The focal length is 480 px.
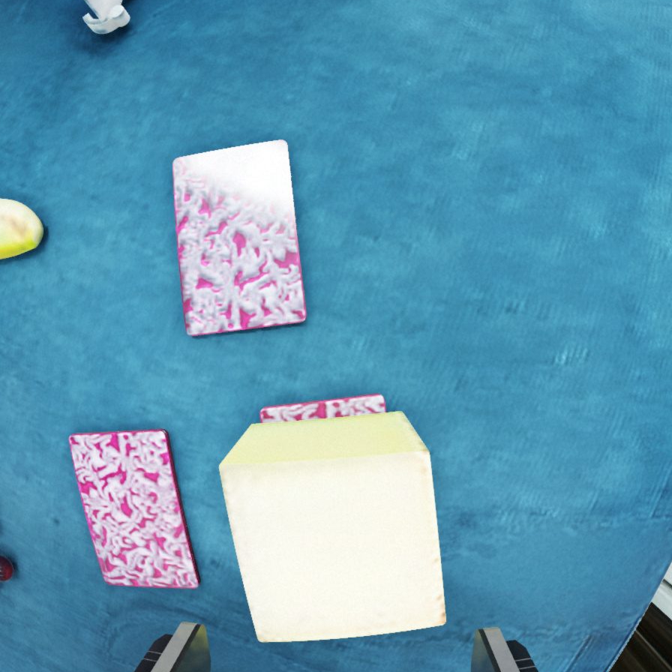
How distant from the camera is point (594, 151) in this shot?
218 millimetres

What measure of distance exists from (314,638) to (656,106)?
12.65 inches

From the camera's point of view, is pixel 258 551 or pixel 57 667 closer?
pixel 258 551

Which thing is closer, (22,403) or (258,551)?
(258,551)

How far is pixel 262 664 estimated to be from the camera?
9.12 inches

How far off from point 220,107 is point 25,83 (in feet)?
0.452

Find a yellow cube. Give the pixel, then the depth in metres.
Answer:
(313,519), 0.156 metres

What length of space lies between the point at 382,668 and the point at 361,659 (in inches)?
0.56

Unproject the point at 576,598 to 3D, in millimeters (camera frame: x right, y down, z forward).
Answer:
(136, 154, 226)

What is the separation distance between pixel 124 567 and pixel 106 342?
12.3 centimetres

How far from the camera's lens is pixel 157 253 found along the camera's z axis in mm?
226

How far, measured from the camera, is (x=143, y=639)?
0.233 meters

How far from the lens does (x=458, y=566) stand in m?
0.227

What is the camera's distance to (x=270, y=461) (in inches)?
6.16

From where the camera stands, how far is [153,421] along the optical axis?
22.9 centimetres

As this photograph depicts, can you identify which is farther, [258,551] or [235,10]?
[235,10]

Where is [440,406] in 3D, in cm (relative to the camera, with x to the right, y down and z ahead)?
(5.0, 3.4, 22.4)

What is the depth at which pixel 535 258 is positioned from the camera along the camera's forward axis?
0.725 ft
